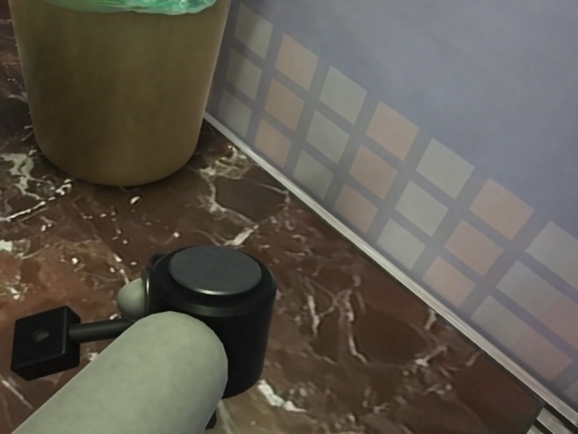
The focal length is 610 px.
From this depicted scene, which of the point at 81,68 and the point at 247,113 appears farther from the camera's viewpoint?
the point at 247,113

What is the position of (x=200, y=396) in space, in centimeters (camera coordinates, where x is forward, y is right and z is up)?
(24.9, -3.6, -7.3)

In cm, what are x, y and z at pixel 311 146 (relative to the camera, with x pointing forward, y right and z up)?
(82.5, 3.0, 9.5)

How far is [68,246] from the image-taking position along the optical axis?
0.700 m

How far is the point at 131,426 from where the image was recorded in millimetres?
213

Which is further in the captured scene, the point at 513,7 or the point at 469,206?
the point at 469,206

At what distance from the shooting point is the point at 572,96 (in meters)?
0.567

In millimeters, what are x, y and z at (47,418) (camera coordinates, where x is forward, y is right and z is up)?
(209, -82, -69)

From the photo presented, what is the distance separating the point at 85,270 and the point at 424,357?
39.9 centimetres

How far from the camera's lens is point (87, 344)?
2.059 feet

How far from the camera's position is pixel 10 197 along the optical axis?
2.382ft

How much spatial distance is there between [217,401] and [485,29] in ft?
1.552

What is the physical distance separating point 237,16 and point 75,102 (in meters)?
0.259

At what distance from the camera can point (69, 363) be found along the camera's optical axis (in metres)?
0.424

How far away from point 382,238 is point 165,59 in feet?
1.195

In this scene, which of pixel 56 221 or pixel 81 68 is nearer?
pixel 81 68

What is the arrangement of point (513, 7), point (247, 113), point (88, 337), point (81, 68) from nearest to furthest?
point (88, 337)
point (513, 7)
point (81, 68)
point (247, 113)

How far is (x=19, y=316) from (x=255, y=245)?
0.914ft

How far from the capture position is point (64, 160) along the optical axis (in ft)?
2.447

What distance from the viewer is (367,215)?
813mm

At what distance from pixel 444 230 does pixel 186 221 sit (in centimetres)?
31.7

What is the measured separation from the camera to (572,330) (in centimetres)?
68.3

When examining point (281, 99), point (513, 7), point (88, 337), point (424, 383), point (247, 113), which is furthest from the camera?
point (247, 113)
